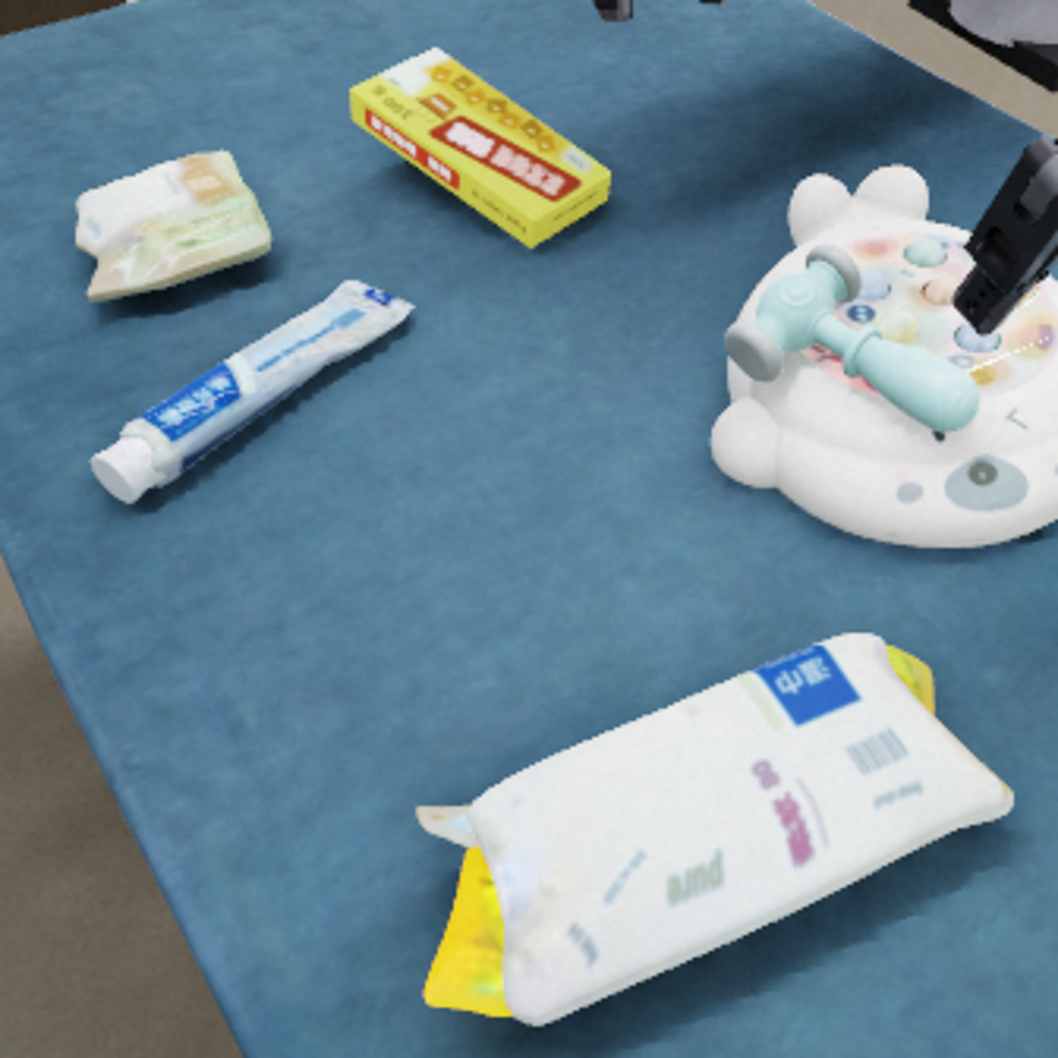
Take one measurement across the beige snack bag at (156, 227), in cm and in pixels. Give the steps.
Actual span ≈ 10.7 cm
Edge pixels: (82, 251), (254, 196)
Apparent span = √((254 − 82)² + (251 − 196)²) = 181 px
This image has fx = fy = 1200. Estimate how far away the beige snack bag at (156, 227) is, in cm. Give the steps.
Distance from the camera = focal length × actual span ÷ apparent span = 1200 × 10.7 ÷ 181 = 70.9 cm
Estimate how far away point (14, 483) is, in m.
0.624
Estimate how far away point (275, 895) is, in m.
0.475
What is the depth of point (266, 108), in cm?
86.8
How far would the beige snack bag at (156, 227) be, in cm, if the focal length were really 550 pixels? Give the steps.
Distance from the camera = focal length × actual span ÷ apparent span = 550 × 10.7 ÷ 181 = 32.5 cm
